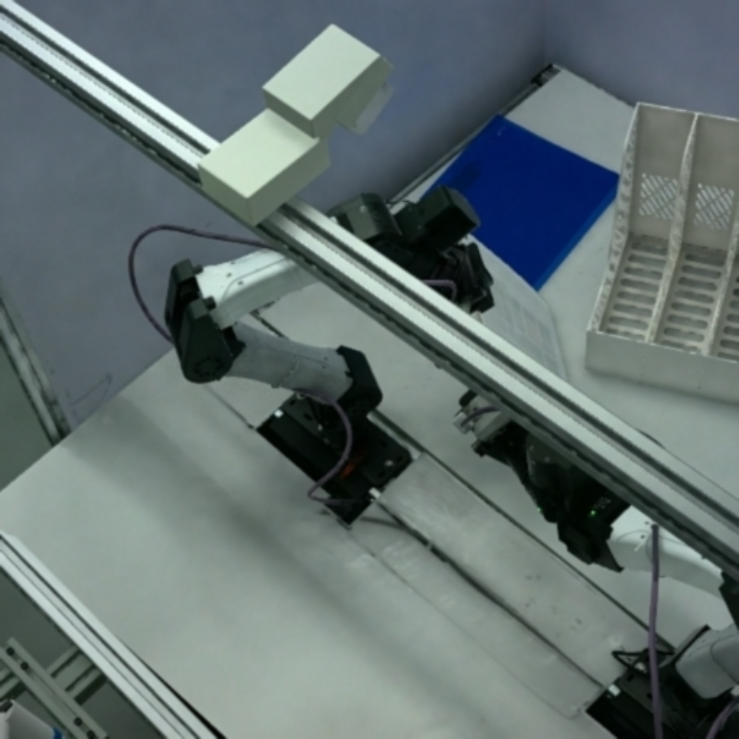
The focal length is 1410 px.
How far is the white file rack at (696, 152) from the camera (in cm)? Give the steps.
True span ≈ 38.1 cm
Edge pixels: (659, 386), (706, 114)
Span in pixels = sqrt((706 - 659)^2 + (386 - 114)^2) = 276 px
Depth = focal length * true span / span in pixels = 1410 * 38.1 / 276 = 194.6 cm
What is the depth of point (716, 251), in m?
2.124
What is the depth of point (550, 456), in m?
1.516
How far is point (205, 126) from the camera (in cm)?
188.2
